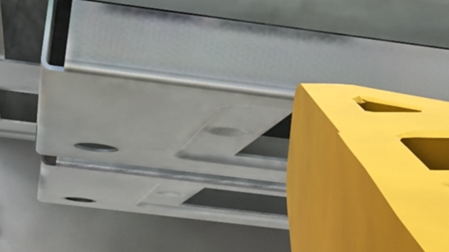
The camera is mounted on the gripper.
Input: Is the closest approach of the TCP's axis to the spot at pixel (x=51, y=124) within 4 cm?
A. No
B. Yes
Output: A
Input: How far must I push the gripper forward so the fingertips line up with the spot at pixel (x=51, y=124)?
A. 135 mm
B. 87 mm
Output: B
